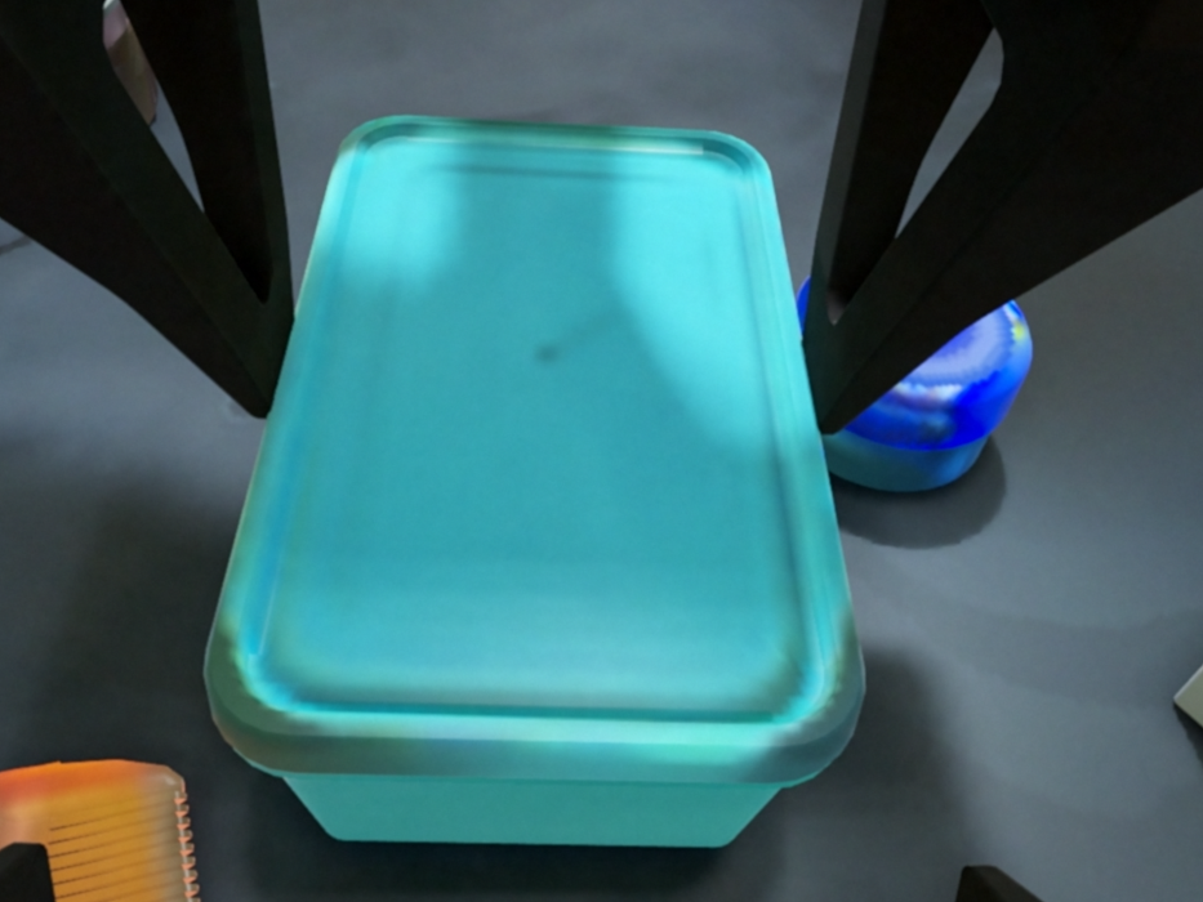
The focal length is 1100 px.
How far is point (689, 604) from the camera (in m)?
0.120
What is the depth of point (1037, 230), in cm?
9.2
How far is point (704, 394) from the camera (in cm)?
14.2
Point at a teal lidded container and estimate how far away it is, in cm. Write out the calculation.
Position in the image: (460, 374)
Endpoints: (260, 442), (823, 455)
Size in the image = √((823 - 260)² + (455 - 442)²) = 563 px
Real size ≈ 6.7 cm
Depth = focal length × real size / size in the image = 1100 × 6.7 / 563 = 13.1 cm
